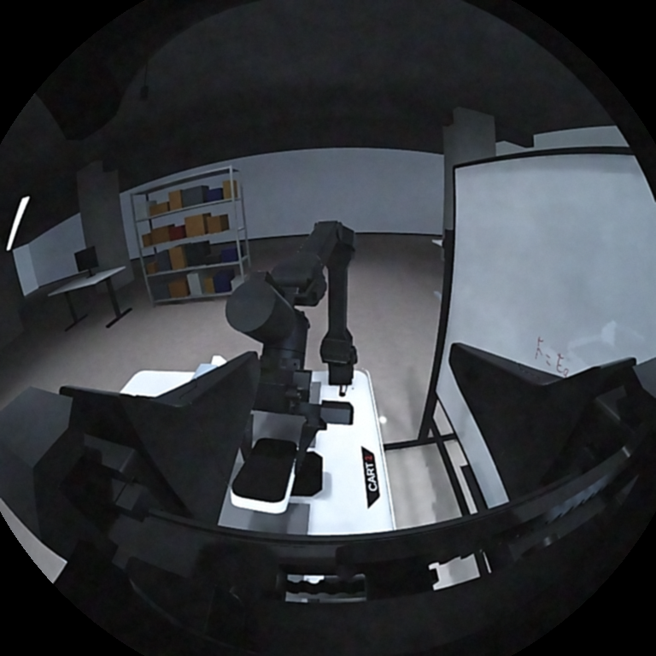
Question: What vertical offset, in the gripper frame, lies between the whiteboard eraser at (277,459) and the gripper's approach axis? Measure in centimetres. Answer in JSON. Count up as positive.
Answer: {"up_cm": -19.8}

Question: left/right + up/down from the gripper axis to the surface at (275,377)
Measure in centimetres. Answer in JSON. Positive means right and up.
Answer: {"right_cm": -6.8, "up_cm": -9.1}

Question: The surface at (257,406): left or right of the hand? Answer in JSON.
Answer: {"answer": "left"}

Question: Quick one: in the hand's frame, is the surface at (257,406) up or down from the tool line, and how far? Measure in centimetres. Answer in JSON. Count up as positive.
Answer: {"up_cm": -10.7}

